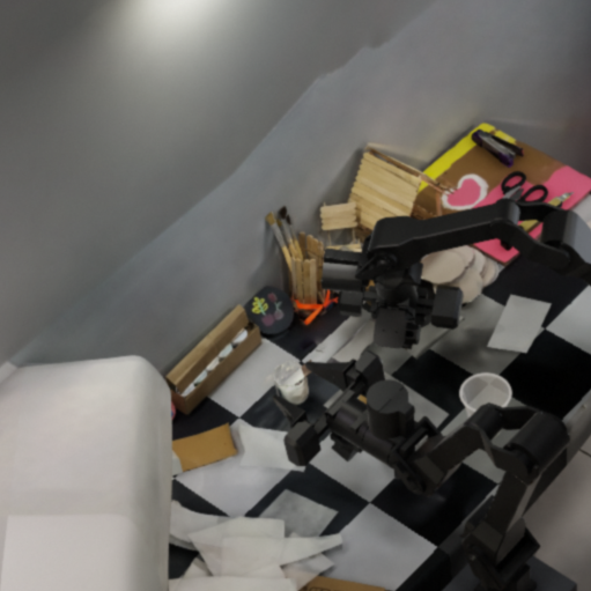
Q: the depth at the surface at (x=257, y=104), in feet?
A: 9.5
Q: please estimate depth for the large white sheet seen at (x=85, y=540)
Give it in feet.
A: 8.3
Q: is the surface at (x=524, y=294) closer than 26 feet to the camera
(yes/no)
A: Yes.
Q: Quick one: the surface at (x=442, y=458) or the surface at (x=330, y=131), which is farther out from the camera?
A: surface at (x=330, y=131)
